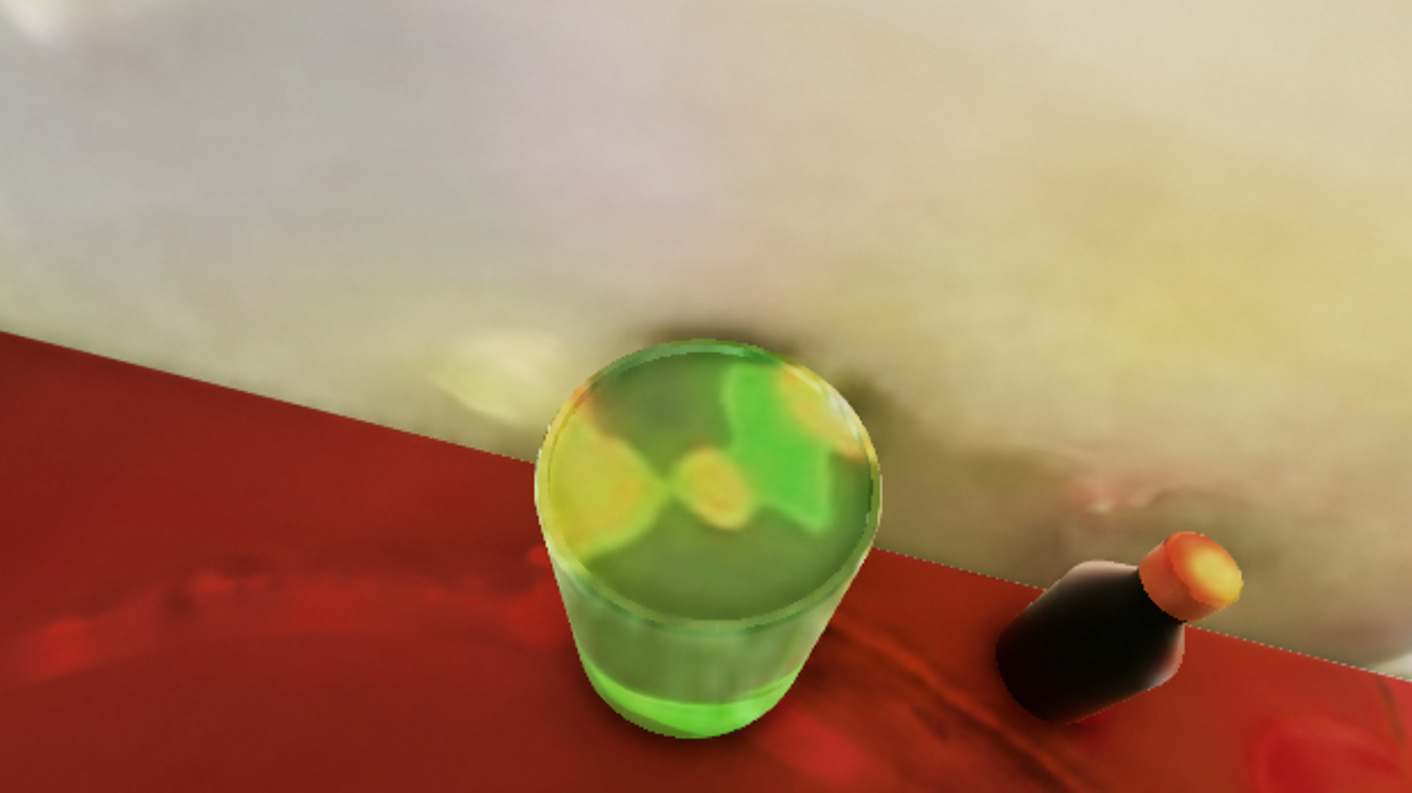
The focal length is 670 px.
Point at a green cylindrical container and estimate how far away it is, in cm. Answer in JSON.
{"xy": [733, 564], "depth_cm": 14.8}
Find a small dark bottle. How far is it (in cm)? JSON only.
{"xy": [1108, 662], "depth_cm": 19.5}
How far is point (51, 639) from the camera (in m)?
0.205
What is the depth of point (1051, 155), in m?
0.134
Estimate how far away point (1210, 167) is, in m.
0.130
